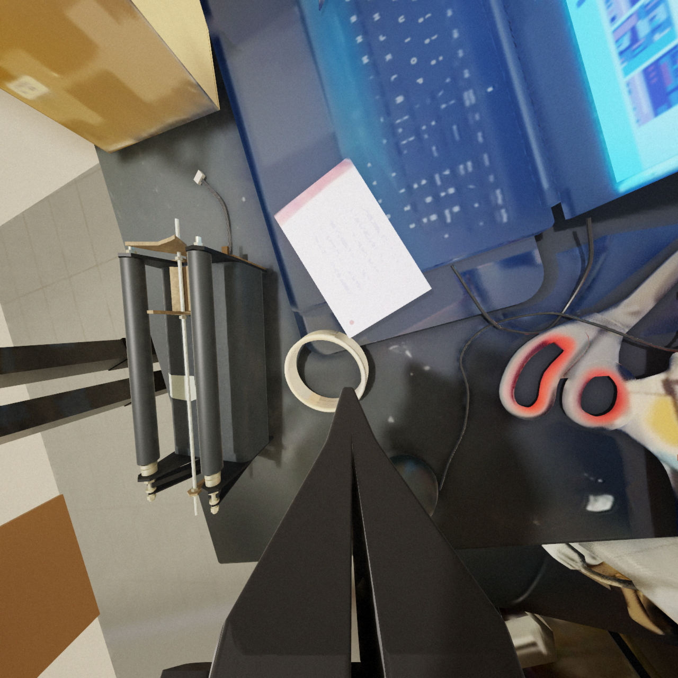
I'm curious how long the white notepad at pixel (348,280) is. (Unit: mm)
138 mm.
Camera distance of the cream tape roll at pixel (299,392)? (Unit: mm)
252 mm.
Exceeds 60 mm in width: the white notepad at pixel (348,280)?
Yes.
